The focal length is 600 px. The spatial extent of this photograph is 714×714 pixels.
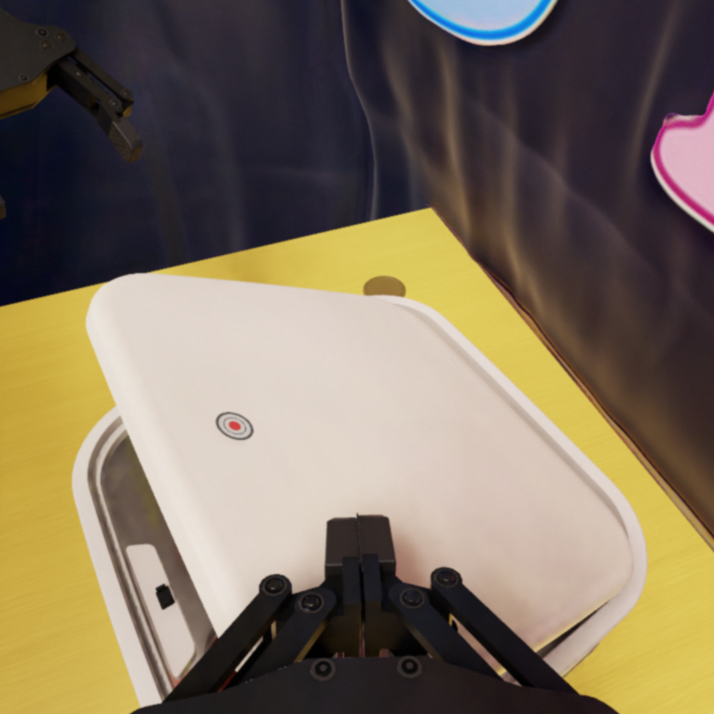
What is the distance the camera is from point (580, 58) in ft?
1.386

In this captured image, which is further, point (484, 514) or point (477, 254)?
point (477, 254)

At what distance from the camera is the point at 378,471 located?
22.3 centimetres

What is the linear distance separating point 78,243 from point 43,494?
78.1cm

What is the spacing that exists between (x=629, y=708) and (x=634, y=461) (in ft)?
0.778

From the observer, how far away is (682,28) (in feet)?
1.078

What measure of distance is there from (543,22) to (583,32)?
42mm

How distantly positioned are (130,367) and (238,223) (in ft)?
3.724

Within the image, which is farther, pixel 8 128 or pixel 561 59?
pixel 8 128

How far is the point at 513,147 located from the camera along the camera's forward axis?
558 mm

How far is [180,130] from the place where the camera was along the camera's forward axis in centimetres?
122.3

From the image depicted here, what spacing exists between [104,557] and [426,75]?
625 mm

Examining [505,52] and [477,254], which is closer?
[505,52]

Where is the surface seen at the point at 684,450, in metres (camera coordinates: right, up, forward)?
(0.290, -0.082, 0.538)

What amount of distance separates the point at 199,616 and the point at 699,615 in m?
0.429

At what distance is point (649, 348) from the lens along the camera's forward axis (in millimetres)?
501

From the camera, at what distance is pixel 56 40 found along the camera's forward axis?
0.313m

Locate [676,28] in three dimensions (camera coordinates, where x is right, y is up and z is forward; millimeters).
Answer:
(182, 188, 334)

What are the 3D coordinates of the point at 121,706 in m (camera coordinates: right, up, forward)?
(-0.188, -0.277, 0.488)

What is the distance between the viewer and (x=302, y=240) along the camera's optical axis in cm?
88.7

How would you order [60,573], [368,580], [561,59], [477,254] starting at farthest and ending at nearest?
1. [477,254]
2. [60,573]
3. [561,59]
4. [368,580]

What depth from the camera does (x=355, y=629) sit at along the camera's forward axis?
13.9 centimetres

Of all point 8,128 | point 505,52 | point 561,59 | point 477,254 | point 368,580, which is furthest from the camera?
point 8,128
